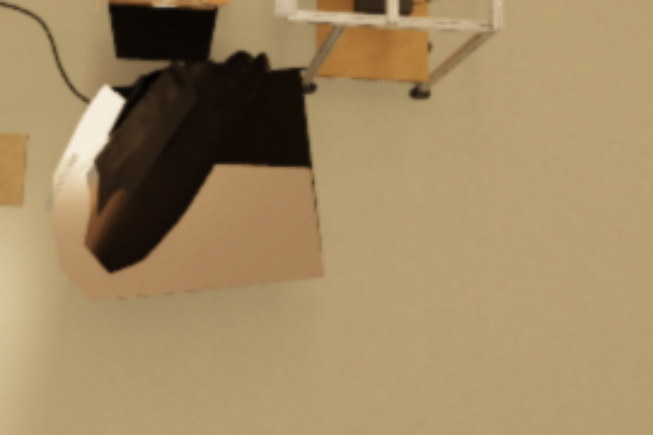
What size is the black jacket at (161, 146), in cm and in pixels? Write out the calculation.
Real size ≈ 43.9 cm
Endpoints: (96, 259), (212, 58)
Apparent size = sqrt((212 - 96)^2 + (259 - 58)^2) = 232 px
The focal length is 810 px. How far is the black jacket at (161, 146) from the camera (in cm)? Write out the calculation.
Distance = focal length * real size / apparent size = 810 * 43.9 / 232 = 153.3 cm
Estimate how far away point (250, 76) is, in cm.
156.7
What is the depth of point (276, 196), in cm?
155.4
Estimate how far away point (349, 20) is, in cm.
158.7
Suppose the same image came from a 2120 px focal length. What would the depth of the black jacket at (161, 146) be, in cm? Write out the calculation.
Distance = focal length * real size / apparent size = 2120 * 43.9 / 232 = 401.2 cm
